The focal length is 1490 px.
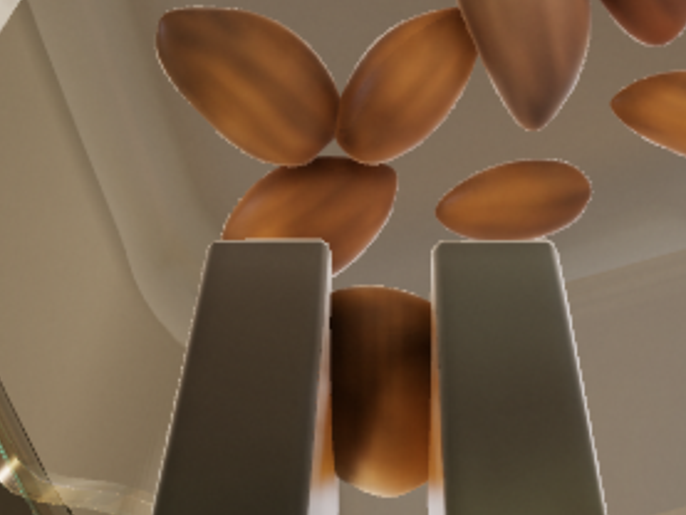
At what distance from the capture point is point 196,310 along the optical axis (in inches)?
3.15

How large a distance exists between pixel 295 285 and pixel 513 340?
0.042 ft

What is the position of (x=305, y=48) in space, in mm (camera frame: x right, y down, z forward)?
(-3, -18, 130)

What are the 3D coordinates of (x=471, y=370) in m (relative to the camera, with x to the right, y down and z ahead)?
(0.006, 0.006, 0.075)

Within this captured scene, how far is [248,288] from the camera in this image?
0.082 m

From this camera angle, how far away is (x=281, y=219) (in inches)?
5.34

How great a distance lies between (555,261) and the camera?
8.4cm

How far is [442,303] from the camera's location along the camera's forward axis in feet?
0.263

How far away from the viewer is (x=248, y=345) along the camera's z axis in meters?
0.077

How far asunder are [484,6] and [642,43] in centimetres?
1.7

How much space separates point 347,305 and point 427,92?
4.8cm

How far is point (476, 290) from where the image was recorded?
81 mm

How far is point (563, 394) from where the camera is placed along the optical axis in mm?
73
